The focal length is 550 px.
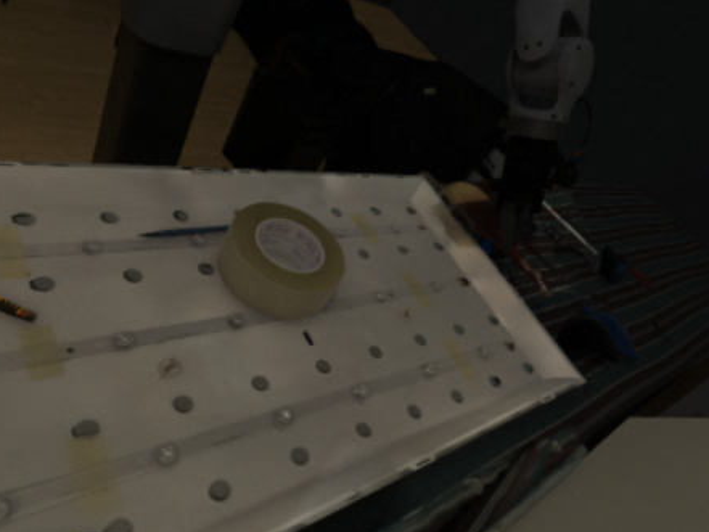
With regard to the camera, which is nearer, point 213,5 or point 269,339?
point 269,339

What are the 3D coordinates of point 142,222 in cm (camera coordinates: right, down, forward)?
(-22.5, -4.6, 59.3)

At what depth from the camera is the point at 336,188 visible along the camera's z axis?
2.619 ft

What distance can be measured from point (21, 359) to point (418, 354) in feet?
1.313

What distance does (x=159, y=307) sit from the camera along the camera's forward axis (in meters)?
0.530

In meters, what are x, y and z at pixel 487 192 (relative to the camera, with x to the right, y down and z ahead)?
(0.266, -0.147, 1.078)

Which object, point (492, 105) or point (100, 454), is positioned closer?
point (100, 454)

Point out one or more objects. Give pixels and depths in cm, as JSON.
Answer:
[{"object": "pale yellow tape roll", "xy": [269, 222], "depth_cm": 61.6}, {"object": "wide flat paintbrush", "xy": [475, 217], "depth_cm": 80.4}, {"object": "black curved sheet", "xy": [574, 333], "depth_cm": 80.4}]

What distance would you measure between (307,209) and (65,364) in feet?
1.224

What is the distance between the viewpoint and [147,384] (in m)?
0.473

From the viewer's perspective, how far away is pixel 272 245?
2.140 feet

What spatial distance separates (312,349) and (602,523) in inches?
12.85

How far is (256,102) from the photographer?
2.079 m

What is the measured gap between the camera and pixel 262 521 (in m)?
0.425

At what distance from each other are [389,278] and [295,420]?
270 millimetres

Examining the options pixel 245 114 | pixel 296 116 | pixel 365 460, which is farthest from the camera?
pixel 245 114

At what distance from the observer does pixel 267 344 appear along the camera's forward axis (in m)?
0.561

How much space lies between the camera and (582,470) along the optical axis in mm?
645
